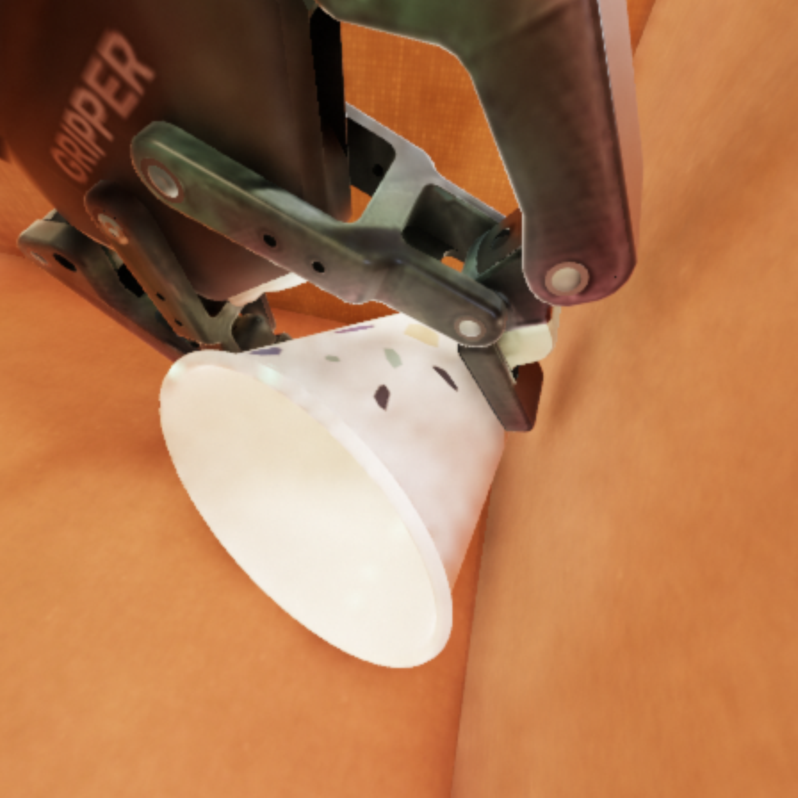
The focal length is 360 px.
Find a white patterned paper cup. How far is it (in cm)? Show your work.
Position in the image: (383, 424)
Edges: (279, 344), (448, 635)
Apparent size = √((448 - 279)² + (635 - 344)²) = 337 px
True size ≈ 6.3 cm
Depth = focal length × true size / apparent size = 360 × 6.3 / 337 = 6.7 cm
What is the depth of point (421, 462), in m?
0.066
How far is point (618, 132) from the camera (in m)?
0.039
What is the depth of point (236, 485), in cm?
12.0
